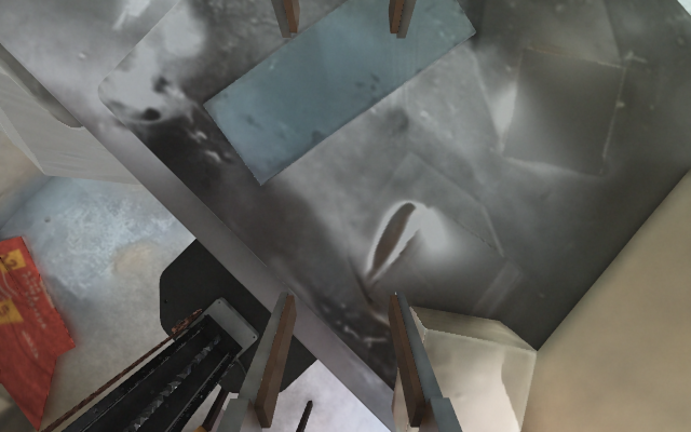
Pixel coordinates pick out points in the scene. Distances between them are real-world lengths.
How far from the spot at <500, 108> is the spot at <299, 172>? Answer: 160mm.
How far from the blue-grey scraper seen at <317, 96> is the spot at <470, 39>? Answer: 122mm.
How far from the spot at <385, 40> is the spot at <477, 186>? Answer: 129mm.
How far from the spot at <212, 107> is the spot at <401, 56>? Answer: 145mm.
